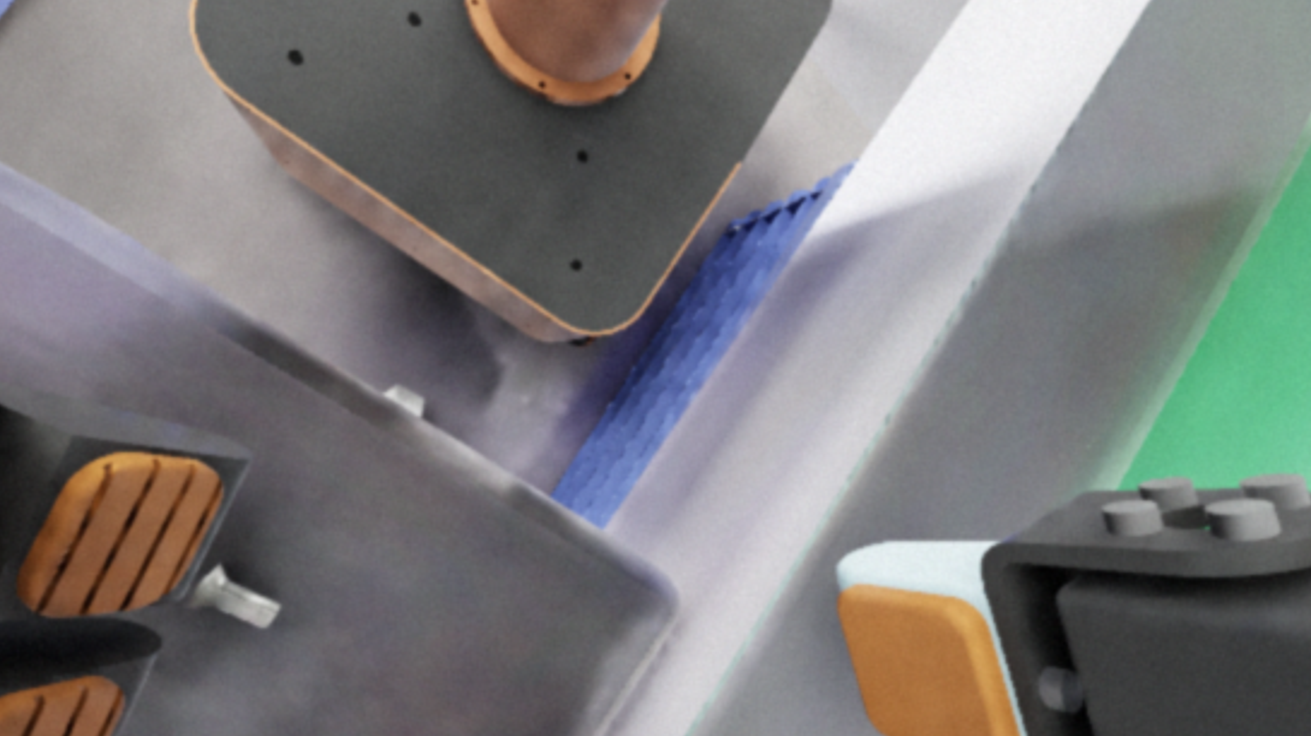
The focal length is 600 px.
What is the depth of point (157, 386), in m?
0.091
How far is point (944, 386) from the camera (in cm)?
11.1
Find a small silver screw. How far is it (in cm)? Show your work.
Pixel: (220, 592)
Edge pixels: (200, 584), (266, 626)
Apparent span = sqrt((266 - 200)**2 + (626 - 584)**2) = 78 px
Actual span ~ 1.2 cm
Depth = focal length * actual span / apparent span = 600 * 1.2 / 78 = 9.2 cm
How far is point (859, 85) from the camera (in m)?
1.016
